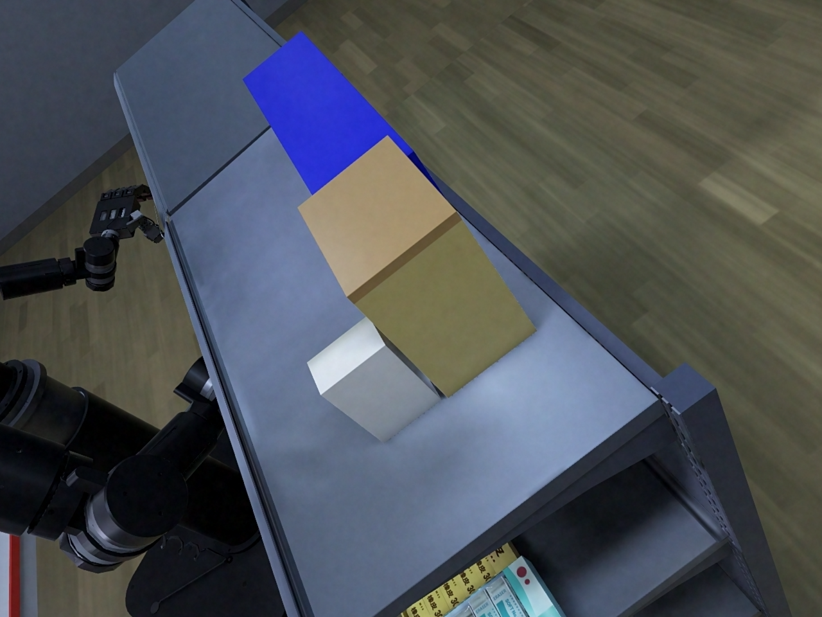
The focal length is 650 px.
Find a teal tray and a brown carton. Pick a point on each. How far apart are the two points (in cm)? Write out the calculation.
Teal tray: pixel (527, 592), depth ~ 70.5 cm
Brown carton: pixel (380, 222), depth ~ 44.8 cm
Gap across the image ~ 39.4 cm
Depth gap = 70.5 - 44.8 = 25.7 cm
Straight-line distance = sqrt(gap across the image**2 + depth gap**2) = sqrt(39.4**2 + 25.7**2) = 47.0 cm
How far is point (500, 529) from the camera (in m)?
0.461
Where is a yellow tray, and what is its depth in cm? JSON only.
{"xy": [499, 561], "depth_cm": 74.0}
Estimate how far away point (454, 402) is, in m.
0.524
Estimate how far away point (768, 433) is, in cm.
156.6
